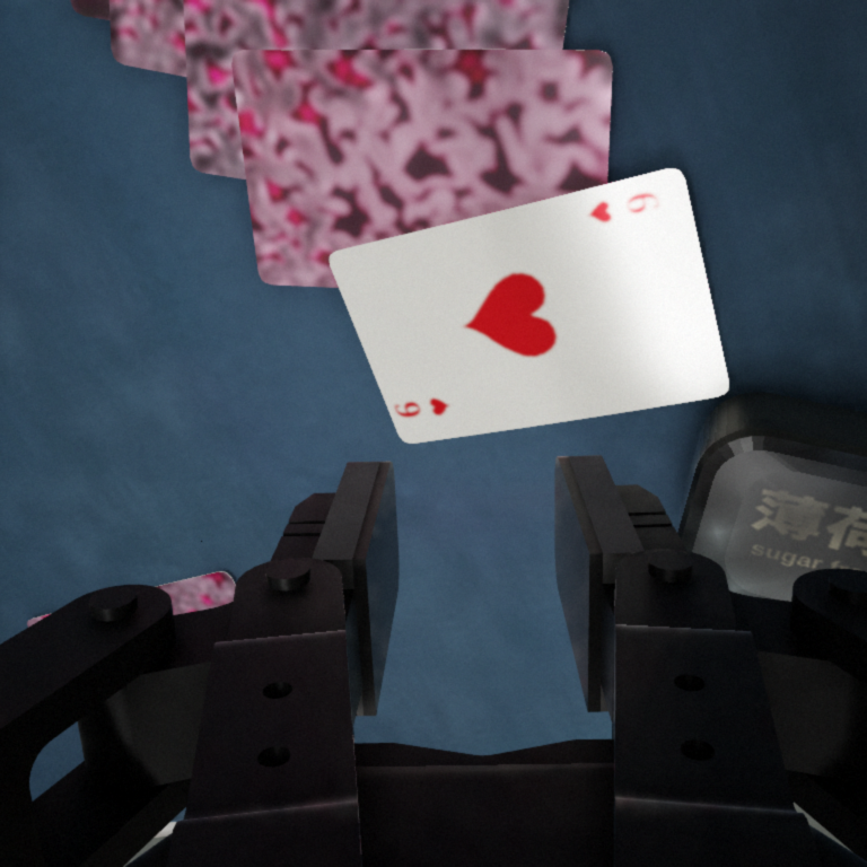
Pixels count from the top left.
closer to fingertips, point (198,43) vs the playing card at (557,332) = The playing card at (557,332).
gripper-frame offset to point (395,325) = Left by 1.9 cm, up by 0.7 cm, forward by 10.7 cm.
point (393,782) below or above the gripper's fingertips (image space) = Below.
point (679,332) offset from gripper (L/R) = Right by 4.8 cm.
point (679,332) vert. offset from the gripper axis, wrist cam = Up by 1.0 cm.
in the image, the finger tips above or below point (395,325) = Below.
